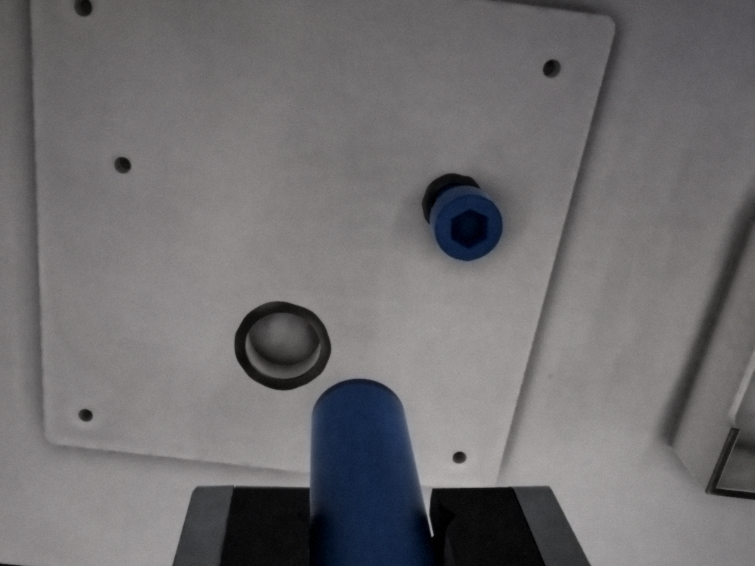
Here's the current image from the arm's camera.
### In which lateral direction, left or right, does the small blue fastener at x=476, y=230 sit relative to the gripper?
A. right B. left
A

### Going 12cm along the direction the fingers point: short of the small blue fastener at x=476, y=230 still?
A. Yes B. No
B

